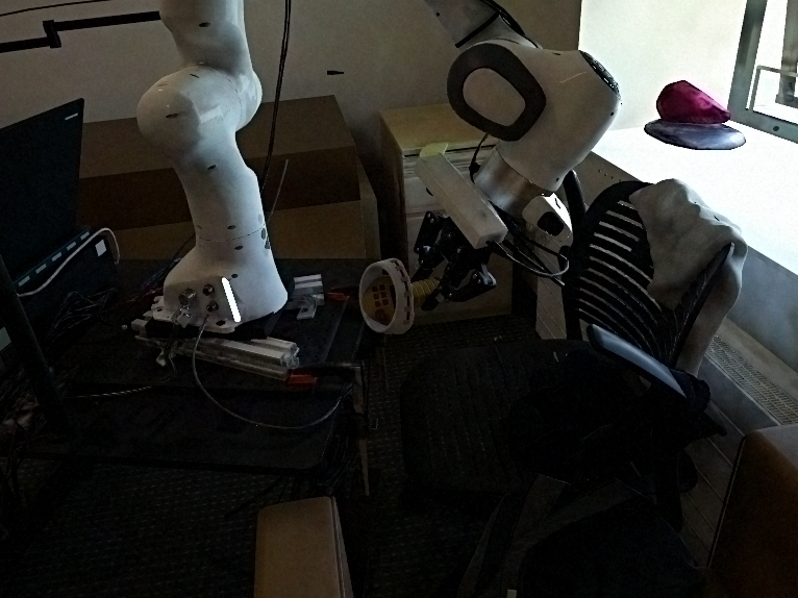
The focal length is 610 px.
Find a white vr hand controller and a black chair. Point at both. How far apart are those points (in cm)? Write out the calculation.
White vr hand controller: pixel (389, 294), depth ≈ 78.9 cm
Black chair: pixel (580, 252), depth ≈ 127.6 cm
Difference across the image ≈ 42.9 cm
Depth difference = 127.6 - 78.9 = 48.7 cm
Total distance = √(difference across the image² + depth difference²) = √(42.9² + 48.7²) = 64.9 cm
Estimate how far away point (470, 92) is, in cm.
65.6
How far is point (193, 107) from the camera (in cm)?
77.3
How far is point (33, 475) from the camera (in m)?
1.766
